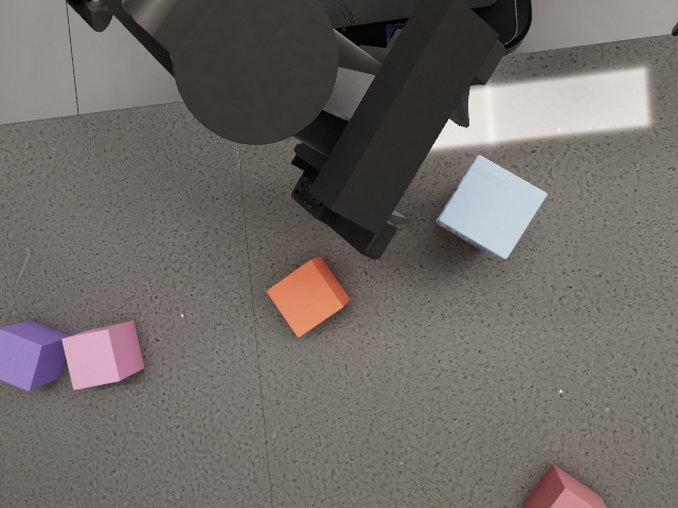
Let me know the depth of the blue block seen at [481, 218].
A. 85.6 cm
B. 41.7 cm
C. 175.6 cm
B.
How far away from the viewer does the orange block seen at [314, 298] sit?
A. 55.4 cm
B. 87.6 cm
A.
Tell me how much more distant point [18, 274] is than point [657, 311].
A. 20.1 cm
B. 10.1 cm
B.
How far is the pink block seen at [122, 347] from where the picture was taken?
A. 85.2 cm
B. 60.6 cm
B.
What's the distance from my viewpoint to point [422, 372]?
A. 128.3 cm
B. 59.6 cm
B.
Judge whether point [85, 411] lies more than 32 cm away from the camera.
A. Yes
B. No
A.
Compute the norm of the vector from the blue block seen at [481, 218] to the pink block seen at [122, 347].
A. 75.4 cm
B. 40.1 cm
B.
